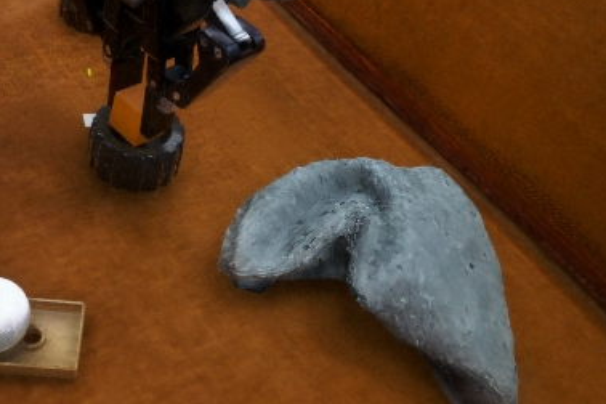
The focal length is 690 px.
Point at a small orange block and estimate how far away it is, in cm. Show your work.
Location: (125, 103)
Edge pixels: (127, 88), (129, 142)
Size in the image = √((129 - 127)² + (142 - 88)²) = 54 px
Real size ≈ 3.3 cm
Distance from the camera = focal length · real size / size in the image = 690 · 3.3 / 54 = 42.2 cm
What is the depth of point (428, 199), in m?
0.387
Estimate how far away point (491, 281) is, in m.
0.384
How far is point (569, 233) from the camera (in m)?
0.465
